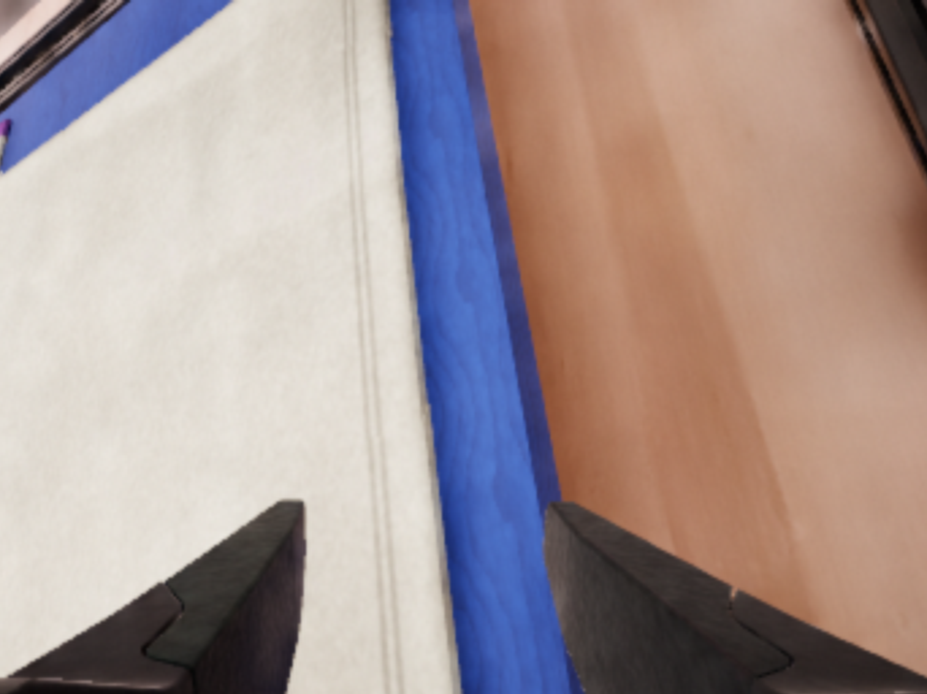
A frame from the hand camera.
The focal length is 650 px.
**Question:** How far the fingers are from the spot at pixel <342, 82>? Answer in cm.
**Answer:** 19.4 cm

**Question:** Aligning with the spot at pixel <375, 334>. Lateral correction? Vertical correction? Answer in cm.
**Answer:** left by 0.6 cm; up by 1.1 cm

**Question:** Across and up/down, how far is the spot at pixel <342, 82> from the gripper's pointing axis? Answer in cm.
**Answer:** left by 1.8 cm; up by 9.0 cm

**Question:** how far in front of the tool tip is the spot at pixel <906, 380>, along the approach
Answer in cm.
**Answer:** 8.7 cm

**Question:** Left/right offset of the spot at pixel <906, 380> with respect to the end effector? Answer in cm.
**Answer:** right by 15.1 cm

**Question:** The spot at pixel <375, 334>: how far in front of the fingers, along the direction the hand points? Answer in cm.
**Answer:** 9.6 cm

